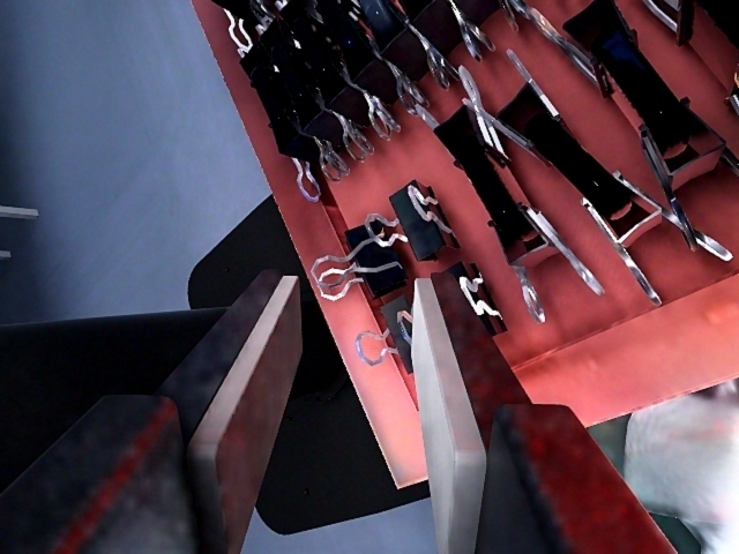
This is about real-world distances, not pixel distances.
> Give me the direct distance from the spot at (x=409, y=296) to the spot at (x=375, y=368).
About 40 mm
> Find out if the black clip @ (x=385, y=264) is farther than 90 mm from the camera
Yes or no?
Yes
> dist the spot at (x=402, y=54) to the black clip @ (x=385, y=264)?
About 89 mm
> Is the spot at (x=633, y=77) nearer to the point the photo was taken from than the spot at (x=402, y=54)? Yes or no?
Yes
> The spot at (x=345, y=329) from the spot at (x=633, y=77), distance?
About 151 mm
